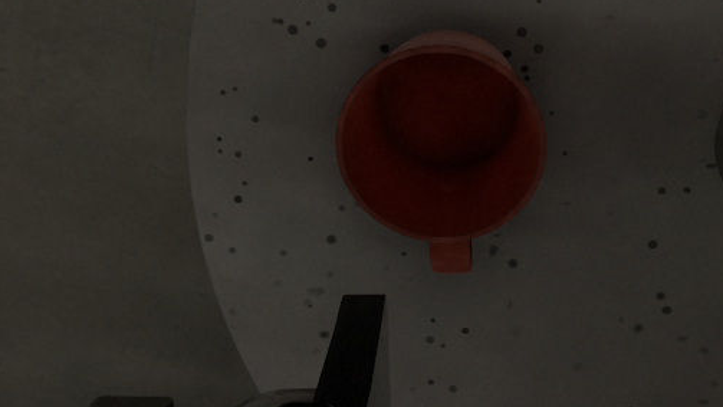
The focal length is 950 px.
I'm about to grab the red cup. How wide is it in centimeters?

5.7 cm

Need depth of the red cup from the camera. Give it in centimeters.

29.5 cm

